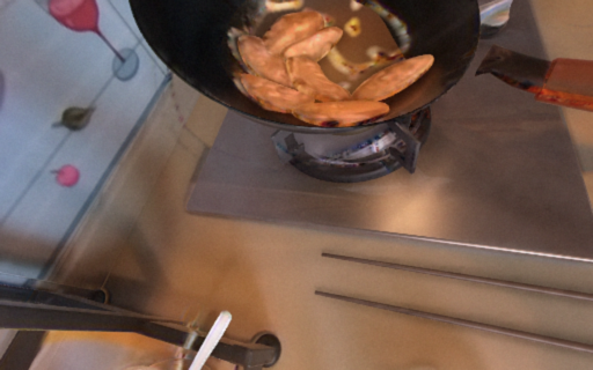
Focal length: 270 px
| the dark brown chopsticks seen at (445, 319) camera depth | 21.7 cm |
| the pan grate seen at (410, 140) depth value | 24.1 cm |
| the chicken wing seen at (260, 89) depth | 26.2 cm |
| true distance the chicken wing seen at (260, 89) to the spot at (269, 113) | 2.6 cm |
